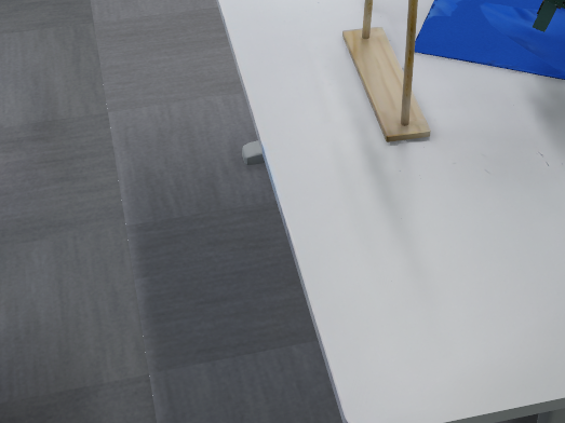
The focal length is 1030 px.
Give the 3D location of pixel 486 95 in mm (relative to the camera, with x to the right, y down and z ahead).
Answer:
(371, -211, 1853)

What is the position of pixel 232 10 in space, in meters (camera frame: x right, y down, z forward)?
(-0.099, -0.405, 2.085)

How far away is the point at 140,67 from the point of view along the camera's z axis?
3.246m

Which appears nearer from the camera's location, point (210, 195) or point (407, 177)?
point (407, 177)

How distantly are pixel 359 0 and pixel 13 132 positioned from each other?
4.332 ft

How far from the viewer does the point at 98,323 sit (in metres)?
2.475

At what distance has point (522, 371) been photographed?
4.556ft

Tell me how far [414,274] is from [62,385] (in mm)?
1103

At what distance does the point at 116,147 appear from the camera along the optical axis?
9.709 ft

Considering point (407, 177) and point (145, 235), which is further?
point (145, 235)

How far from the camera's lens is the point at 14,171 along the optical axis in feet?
9.500

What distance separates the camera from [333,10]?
2077mm

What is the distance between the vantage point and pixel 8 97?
3147 mm

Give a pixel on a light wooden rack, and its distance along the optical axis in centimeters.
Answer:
(404, 108), 174.8 centimeters

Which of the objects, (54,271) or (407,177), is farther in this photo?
(54,271)

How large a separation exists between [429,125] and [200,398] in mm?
876

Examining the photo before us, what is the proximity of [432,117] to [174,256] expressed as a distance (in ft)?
3.345

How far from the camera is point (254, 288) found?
2.539 metres
